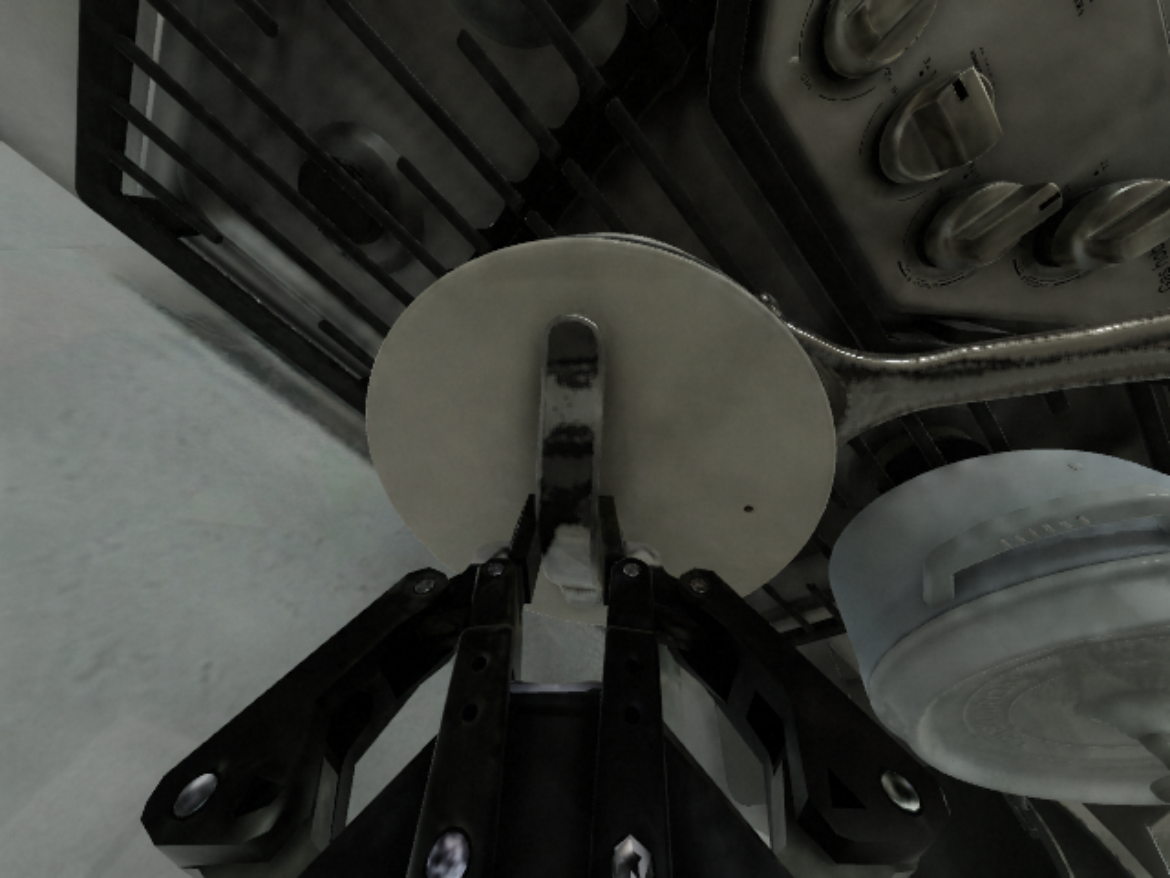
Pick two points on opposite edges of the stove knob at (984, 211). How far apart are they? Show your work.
Physical span ≈ 4.3 cm
Opposite edges: (967, 188), (1012, 248)
Apparent span = sqrt((1012 - 967)^2 + (248 - 188)^2) = 75 px
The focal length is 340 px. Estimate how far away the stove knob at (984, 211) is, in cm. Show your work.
Distance from the camera = focal length * physical span / apparent span = 340 * 4.3 / 75 = 19.5 cm
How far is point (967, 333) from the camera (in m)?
0.221
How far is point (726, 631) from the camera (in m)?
0.085
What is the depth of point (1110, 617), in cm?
15.5
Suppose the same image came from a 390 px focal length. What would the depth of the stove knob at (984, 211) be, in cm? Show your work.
Distance from the camera = focal length * physical span / apparent span = 390 * 4.3 / 75 = 22.4 cm
